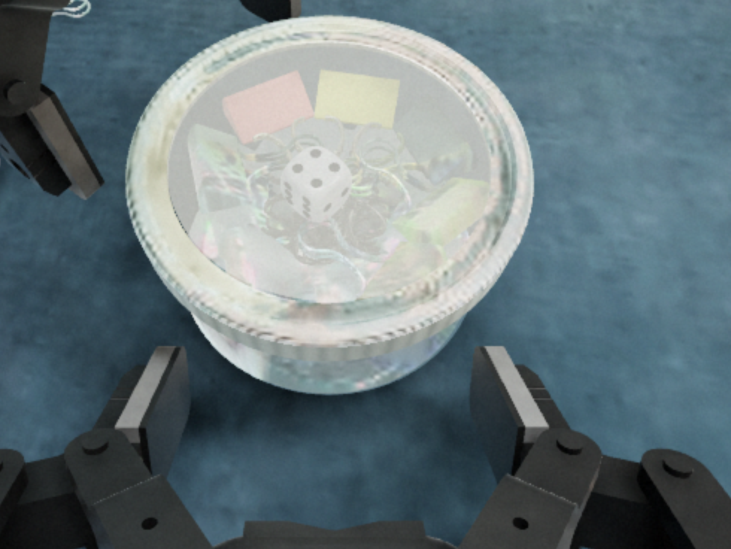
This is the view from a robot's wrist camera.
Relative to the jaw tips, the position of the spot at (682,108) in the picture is higher.
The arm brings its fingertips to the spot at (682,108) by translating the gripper 14.1 cm to the right, 5.9 cm up and 9.7 cm forward.
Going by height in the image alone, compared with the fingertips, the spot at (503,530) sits lower.
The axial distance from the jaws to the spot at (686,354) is 1.8 cm.
